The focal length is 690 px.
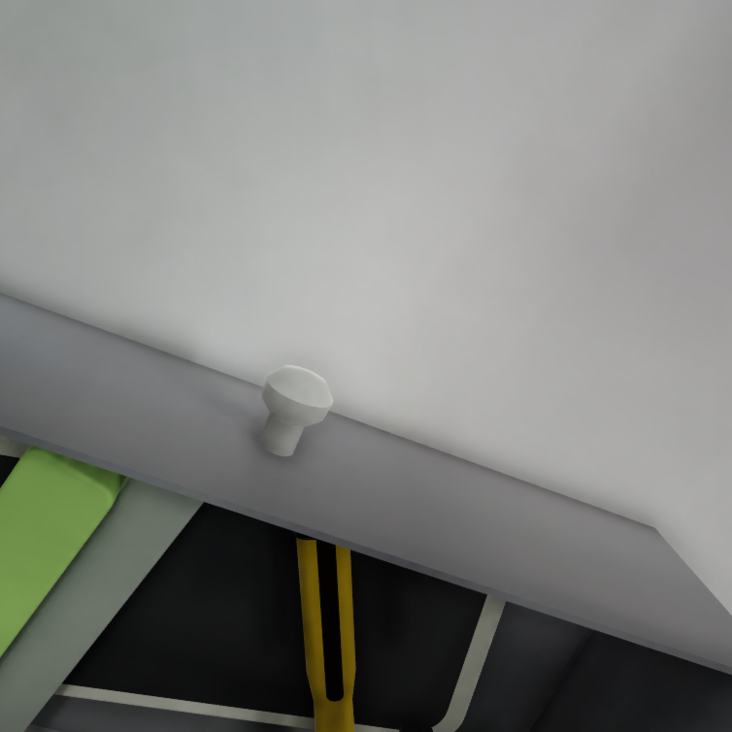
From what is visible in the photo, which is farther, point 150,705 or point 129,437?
point 150,705

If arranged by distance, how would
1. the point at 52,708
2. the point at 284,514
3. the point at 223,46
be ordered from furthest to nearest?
the point at 52,708
the point at 223,46
the point at 284,514

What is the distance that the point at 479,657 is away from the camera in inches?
7.55

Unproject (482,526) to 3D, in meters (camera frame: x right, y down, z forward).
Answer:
(0.025, 0.035, 0.153)

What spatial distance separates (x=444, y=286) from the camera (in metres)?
0.171

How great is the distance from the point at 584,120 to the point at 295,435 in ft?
0.316

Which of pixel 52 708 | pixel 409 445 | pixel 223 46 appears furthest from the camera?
pixel 52 708

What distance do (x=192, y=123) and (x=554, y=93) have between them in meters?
0.081

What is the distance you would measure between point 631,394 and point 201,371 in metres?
0.111

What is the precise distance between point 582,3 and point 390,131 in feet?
0.157

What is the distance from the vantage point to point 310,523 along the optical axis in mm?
124

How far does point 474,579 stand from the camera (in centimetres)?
13.1

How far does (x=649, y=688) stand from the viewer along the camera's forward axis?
180 mm

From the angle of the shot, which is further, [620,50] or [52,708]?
[52,708]

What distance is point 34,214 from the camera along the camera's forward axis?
0.512ft

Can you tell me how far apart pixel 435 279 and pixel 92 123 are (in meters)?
0.086

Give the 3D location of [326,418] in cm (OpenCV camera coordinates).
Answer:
(-1.0, 1.3, 17.3)

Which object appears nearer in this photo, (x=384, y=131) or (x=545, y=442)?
(x=384, y=131)

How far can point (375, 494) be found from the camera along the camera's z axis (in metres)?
0.146

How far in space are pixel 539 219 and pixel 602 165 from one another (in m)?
0.018

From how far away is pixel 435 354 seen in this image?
177 millimetres

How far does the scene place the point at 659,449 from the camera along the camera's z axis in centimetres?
19.2

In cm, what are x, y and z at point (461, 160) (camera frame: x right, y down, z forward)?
(2.2, -4.7, 16.1)
